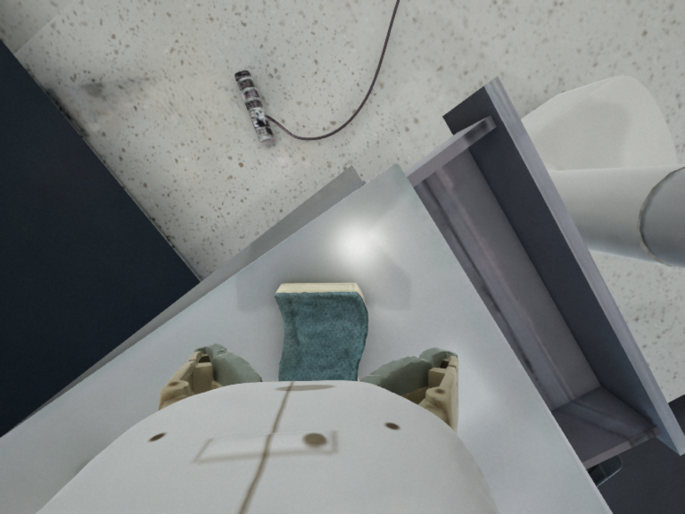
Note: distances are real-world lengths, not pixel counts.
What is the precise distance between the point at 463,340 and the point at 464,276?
6.0 cm

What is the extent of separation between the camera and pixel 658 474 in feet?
2.391

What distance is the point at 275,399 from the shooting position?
6.7 centimetres

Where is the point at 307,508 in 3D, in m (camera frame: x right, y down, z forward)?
(-0.004, 0.031, 0.036)

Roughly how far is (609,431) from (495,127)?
1.734 ft

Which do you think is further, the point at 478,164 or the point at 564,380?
the point at 564,380

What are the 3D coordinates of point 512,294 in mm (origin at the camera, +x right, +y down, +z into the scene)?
(298, 65, 515)

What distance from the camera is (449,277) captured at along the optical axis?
0.252 m

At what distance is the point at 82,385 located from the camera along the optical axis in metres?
0.272

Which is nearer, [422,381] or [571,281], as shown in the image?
[422,381]

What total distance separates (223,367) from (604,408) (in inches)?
26.82

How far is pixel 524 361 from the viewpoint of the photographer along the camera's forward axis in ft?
1.781

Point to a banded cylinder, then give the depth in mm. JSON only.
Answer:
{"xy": [262, 126], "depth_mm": 990}

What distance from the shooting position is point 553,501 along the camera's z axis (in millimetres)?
303

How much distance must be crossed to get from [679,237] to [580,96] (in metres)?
0.574

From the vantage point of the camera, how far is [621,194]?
0.476 metres

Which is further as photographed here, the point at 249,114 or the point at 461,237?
the point at 249,114

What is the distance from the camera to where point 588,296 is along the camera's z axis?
1.343ft
